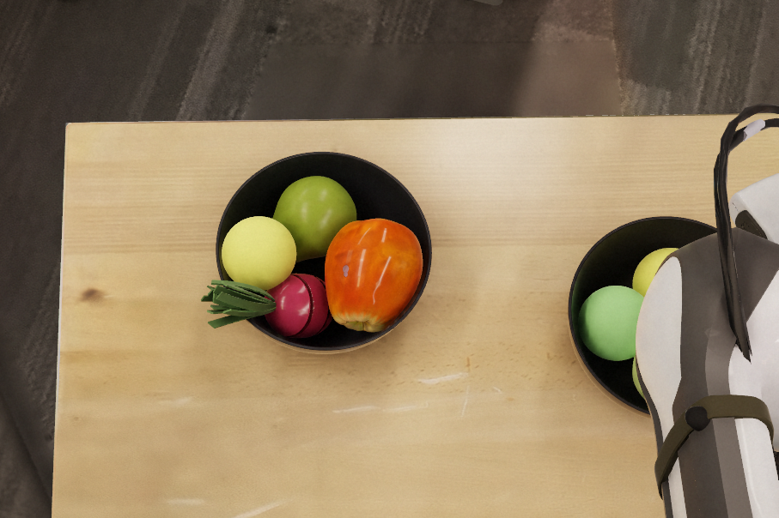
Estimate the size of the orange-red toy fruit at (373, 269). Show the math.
True span: about 9.0 cm
Edge pixels: (373, 218), (373, 331)
Apparent span = 331 - 218 = 113 px
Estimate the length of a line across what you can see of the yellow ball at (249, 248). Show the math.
True span: about 5.8 cm
Edge pixels: (224, 241), (295, 262)
Apparent span = sqrt((295 - 224)^2 + (262 - 241)^2) = 74 px
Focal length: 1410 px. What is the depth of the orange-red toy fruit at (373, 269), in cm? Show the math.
Depth = focal length * true span / apparent span = 1410 * 9.0 / 113 = 112.3 cm
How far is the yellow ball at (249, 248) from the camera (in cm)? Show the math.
Depth = focal length * true span / apparent span = 1410 * 5.8 / 74 = 110.5 cm
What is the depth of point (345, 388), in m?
1.139
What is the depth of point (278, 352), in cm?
114.7
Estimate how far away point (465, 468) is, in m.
1.120
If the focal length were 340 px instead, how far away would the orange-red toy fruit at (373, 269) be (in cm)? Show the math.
Depth = focal length * true span / apparent span = 340 * 9.0 / 113 = 27.1 cm
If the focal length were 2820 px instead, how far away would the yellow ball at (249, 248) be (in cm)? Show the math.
Depth = focal length * true span / apparent span = 2820 * 5.8 / 74 = 221.0 cm
